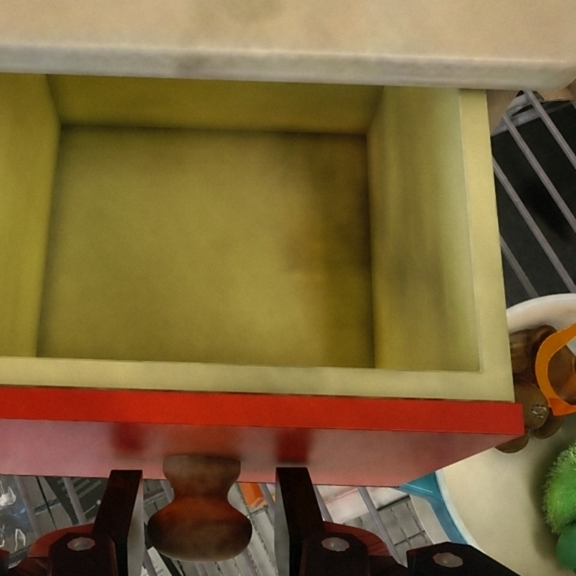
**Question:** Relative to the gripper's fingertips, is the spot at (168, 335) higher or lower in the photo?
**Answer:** higher

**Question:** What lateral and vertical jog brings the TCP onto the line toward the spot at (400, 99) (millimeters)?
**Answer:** 52 millimeters right, then 99 millimeters up

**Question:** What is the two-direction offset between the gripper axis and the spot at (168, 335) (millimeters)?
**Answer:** 13 millimeters left, then 31 millimeters up

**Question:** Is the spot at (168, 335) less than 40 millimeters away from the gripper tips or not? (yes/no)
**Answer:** no

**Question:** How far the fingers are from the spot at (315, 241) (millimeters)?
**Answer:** ~96 millimeters

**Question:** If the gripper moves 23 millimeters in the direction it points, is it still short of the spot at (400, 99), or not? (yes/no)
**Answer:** yes

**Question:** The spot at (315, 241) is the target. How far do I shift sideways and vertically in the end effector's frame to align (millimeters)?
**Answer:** 34 millimeters right, then 58 millimeters up

